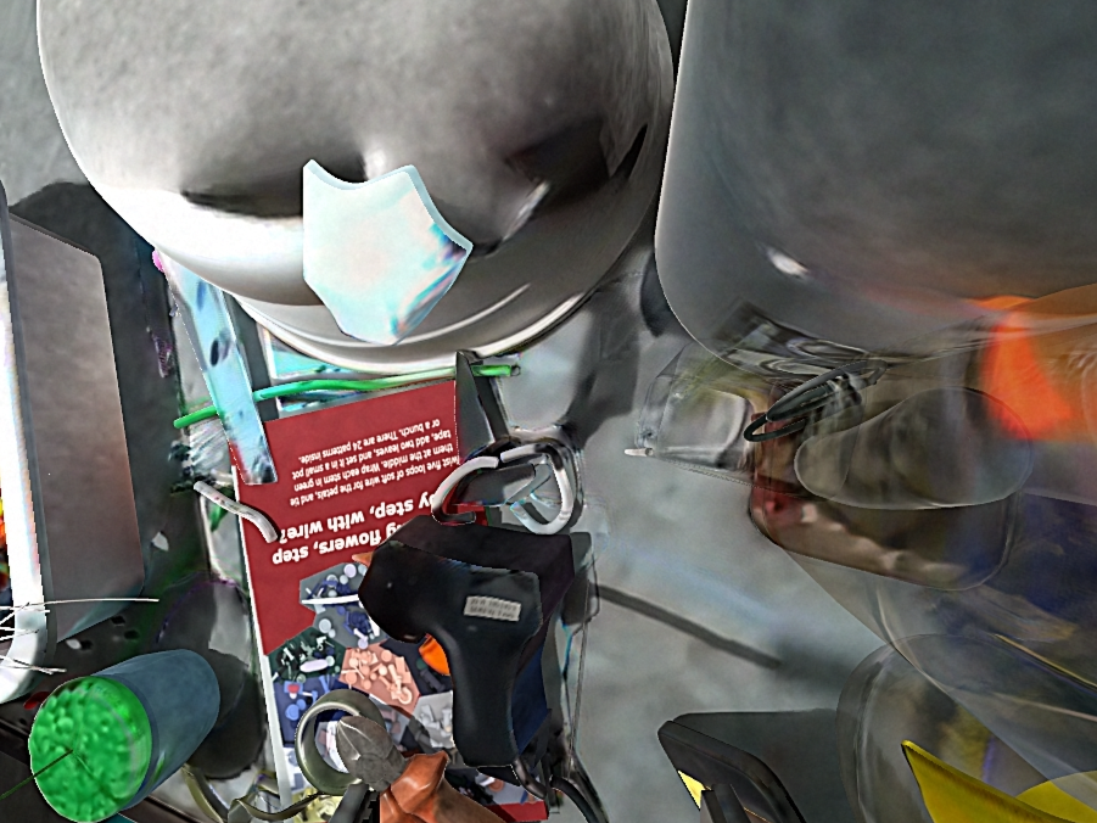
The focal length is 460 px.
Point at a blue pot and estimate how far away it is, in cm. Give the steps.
Position in the image: (163, 699)
Endpoints: (104, 669), (149, 794)
Size in pixels = √((149 - 104)² + (794 - 669)²) = 133 px
True size ≈ 7.0 cm
Distance = focal length · true size / size in pixels = 460 · 7.0 / 133 = 24.2 cm
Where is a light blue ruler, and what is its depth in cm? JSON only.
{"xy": [233, 397], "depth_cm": 29.1}
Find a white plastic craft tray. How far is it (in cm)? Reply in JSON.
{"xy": [54, 378], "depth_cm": 28.5}
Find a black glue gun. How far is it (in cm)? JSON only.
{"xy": [481, 606], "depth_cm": 23.4}
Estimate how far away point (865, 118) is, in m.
0.070
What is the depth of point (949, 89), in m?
0.058
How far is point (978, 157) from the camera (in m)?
0.063
